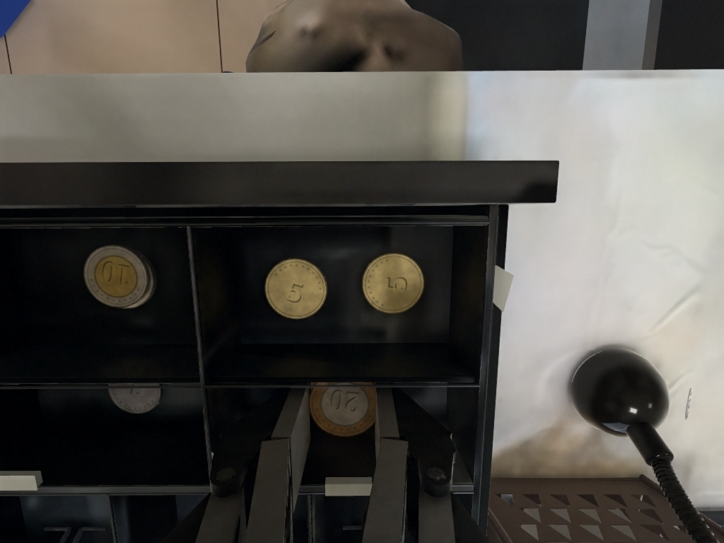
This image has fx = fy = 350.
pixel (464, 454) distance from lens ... 5.4 in
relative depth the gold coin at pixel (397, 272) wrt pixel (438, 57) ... -2.4 in
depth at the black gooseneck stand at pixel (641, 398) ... 6.6 in
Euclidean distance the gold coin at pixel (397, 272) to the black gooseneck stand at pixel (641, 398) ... 5.4 in
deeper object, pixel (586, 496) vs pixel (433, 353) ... pixel (586, 496)
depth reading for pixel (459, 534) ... 3.2 in
